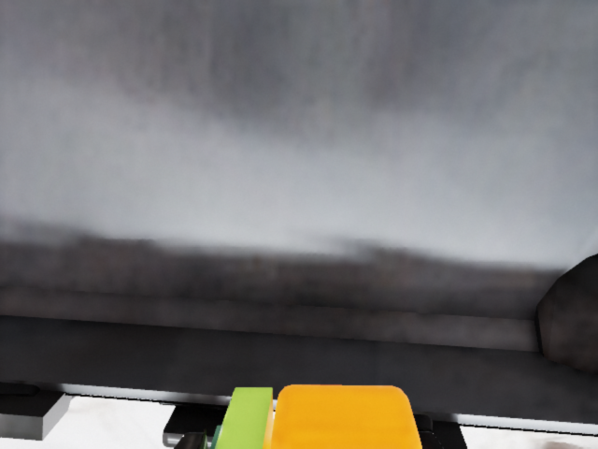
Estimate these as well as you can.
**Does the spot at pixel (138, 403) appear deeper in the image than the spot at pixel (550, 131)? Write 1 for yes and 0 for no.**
1

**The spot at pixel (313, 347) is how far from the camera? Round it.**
18 cm

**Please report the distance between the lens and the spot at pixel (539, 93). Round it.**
17 cm

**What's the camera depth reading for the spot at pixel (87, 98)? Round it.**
18 cm

